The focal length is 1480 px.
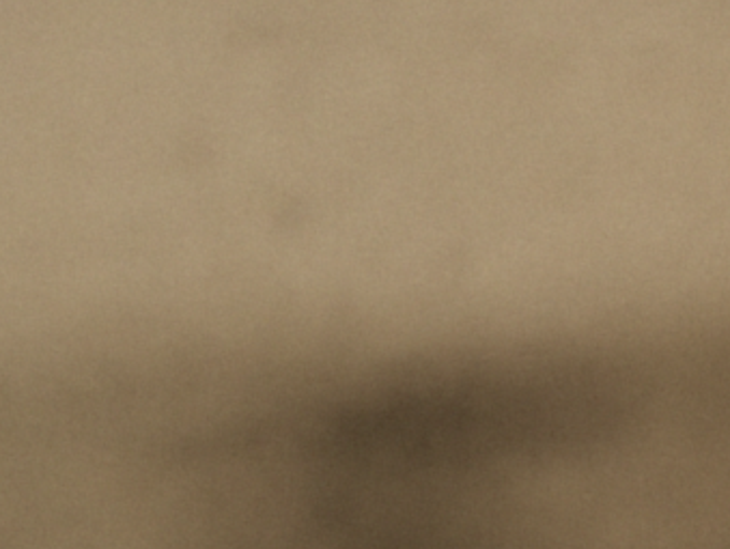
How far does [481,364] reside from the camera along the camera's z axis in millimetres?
154

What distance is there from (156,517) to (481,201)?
45mm

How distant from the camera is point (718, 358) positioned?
16.2cm

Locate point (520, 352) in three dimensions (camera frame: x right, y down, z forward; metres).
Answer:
(0.016, 0.008, 0.155)

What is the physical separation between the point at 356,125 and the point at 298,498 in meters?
0.04

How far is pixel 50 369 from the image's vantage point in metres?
0.14

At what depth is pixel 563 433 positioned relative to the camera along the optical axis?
16.0 centimetres

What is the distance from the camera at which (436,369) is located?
153 mm

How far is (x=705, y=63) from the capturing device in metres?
0.15

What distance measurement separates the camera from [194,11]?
0.13 meters

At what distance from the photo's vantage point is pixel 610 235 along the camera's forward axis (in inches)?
6.00

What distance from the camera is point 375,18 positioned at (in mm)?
136

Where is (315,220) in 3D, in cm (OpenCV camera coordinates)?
(-0.5, -0.5, 14.2)

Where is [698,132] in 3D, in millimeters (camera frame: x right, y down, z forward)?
(34, -15, 151)
